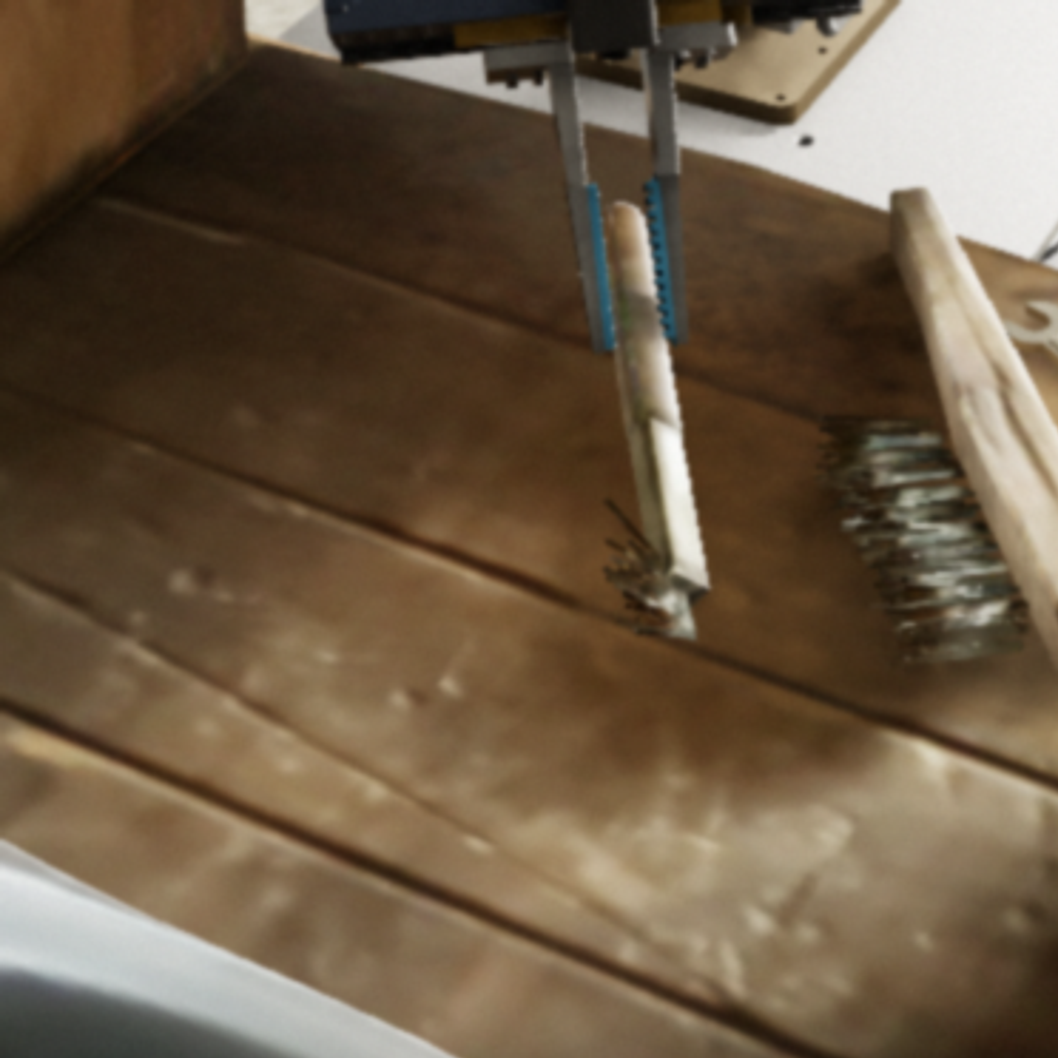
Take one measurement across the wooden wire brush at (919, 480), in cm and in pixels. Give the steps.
Physical size: about 6.9 cm
Edges: (850, 516), (1049, 416)
Size in pixels = sqrt((1049 - 850)^2 + (516 - 416)^2) = 223 px
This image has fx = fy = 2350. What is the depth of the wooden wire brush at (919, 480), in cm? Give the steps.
Distance from the camera = focal length * physical size / size in pixels = 2350 * 6.9 / 223 = 72.7 cm
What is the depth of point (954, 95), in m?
1.46
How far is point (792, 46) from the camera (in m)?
1.48
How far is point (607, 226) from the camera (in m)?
0.74
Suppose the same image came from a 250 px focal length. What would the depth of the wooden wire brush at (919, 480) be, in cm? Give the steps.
Distance from the camera = focal length * physical size / size in pixels = 250 * 6.9 / 223 = 7.7 cm
